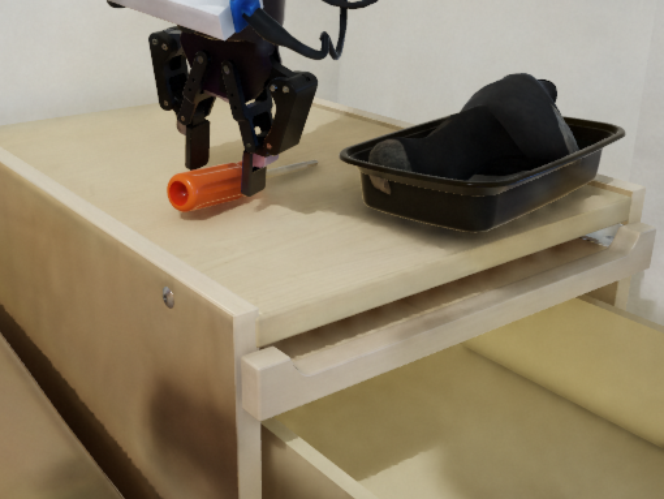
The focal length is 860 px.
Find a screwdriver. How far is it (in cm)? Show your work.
Position in the image: (186, 184)
Opposite edges: (202, 168), (210, 205)
Apparent span = √((210 - 202)² + (205 - 168)²) = 38 px
Actual span ≈ 2.9 cm
Depth = focal length × actual span / apparent span = 860 × 2.9 / 38 = 65.6 cm
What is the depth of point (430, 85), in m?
1.008
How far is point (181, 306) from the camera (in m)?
0.546
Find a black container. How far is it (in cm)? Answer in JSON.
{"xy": [453, 206], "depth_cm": 60.1}
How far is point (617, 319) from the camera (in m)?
0.693
